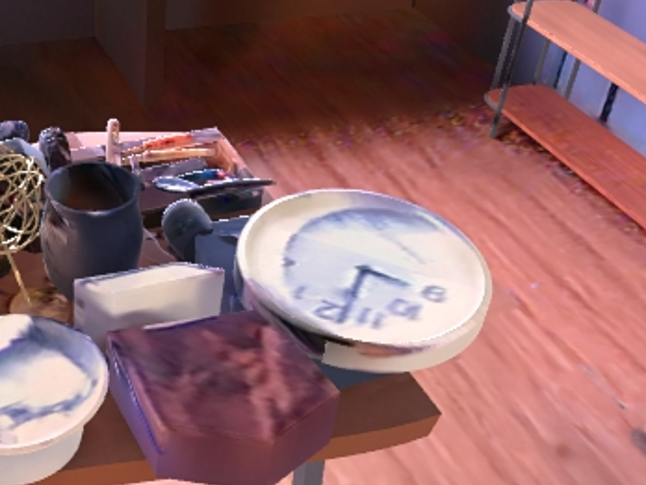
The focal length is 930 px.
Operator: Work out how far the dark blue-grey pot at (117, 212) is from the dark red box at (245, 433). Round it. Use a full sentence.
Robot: Going straight from the dark blue-grey pot at (117, 212) to the dark red box at (245, 433) covers 0.4 m.
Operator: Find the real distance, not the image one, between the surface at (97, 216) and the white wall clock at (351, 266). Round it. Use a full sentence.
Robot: In the real scene, the surface at (97, 216) and the white wall clock at (351, 266) are separated by 0.4 m, point to point.
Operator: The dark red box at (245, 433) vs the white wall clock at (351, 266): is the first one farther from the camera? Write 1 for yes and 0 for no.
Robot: 0
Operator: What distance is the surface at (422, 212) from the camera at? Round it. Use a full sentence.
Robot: The z-distance from the camera to the surface at (422, 212) is 1.5 m.
